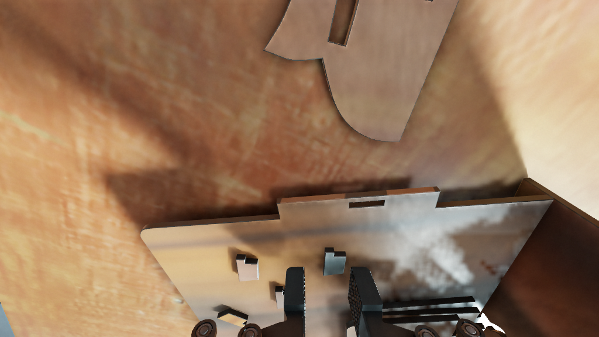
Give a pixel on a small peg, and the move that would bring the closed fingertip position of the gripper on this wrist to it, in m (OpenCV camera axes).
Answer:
(336,261), offset (0.004, -0.010, 0.002)

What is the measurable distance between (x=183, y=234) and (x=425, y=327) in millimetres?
96

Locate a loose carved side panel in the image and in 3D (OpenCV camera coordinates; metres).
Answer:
(405, 41), at (0.032, -0.038, 0.068)

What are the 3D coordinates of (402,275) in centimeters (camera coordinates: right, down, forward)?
(5.1, 5.4, 11.3)

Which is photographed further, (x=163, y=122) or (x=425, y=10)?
(x=163, y=122)

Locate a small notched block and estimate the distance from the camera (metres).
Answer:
(233,315), 0.129 metres

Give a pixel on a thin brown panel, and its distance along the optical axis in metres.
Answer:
[463,314], 0.120 metres

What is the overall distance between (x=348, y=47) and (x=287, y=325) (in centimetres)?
9.3

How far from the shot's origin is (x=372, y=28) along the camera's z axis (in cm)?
6.6

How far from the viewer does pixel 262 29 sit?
0.069 meters

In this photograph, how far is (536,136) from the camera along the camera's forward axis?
8.8 centimetres

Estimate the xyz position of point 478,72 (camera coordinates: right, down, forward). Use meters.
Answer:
(0.060, -0.032, 0.076)

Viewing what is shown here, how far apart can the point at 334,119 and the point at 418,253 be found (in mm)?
73

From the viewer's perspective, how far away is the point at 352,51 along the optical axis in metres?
0.069

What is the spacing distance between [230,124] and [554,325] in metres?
0.150

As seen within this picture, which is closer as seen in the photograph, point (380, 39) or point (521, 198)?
point (380, 39)

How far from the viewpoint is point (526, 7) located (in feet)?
0.218

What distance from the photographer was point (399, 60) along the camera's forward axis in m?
0.071

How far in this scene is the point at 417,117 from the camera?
84 mm

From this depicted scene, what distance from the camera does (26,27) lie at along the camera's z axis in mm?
69
